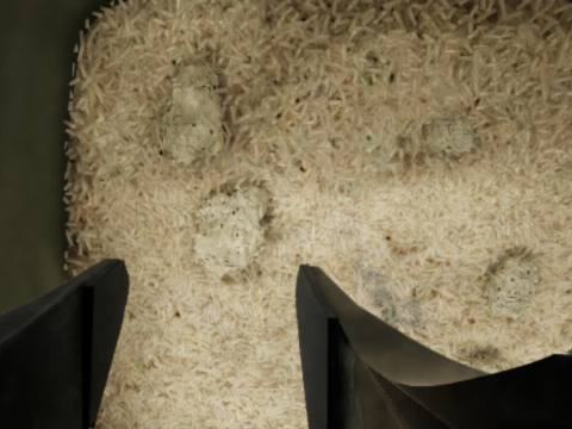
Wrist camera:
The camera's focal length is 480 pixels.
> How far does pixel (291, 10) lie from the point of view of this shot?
roughly 18.2 cm
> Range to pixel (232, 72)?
roughly 19.0 cm
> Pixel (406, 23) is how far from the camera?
roughly 18.5 cm
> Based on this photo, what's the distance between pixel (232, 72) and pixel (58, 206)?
roughly 9.4 cm
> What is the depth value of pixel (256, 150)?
roughly 19.7 cm
